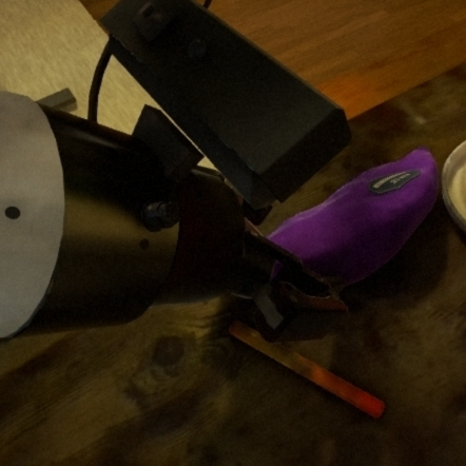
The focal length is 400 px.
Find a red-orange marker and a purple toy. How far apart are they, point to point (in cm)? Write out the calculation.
Red-orange marker: pixel (291, 361), depth: about 29.7 cm
Purple toy: pixel (375, 224), depth: about 30.3 cm
Difference in the image plane: about 12.1 cm
Depth difference = 30.3 - 29.7 = 0.6 cm
Straight-line distance = sqrt(difference in the image plane^2 + depth difference^2) = sqrt(12.1^2 + 0.6^2) = 12.1 cm
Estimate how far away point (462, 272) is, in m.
0.340
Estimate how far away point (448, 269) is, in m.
0.342
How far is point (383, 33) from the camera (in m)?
1.866
